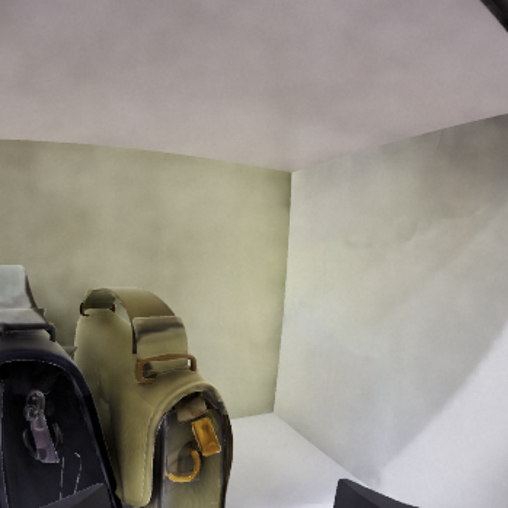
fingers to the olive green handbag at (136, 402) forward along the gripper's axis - 5.8 cm
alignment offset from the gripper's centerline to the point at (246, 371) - 2.5 cm right, 6.4 cm down
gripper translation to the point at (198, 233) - 3.1 cm left, 10.4 cm up, 28.5 cm forward
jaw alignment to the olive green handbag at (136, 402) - 4.2 cm left, 1.1 cm up
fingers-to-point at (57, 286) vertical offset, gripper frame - 5.0 cm up
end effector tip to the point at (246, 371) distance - 32.0 cm
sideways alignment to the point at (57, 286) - 17.2 cm left
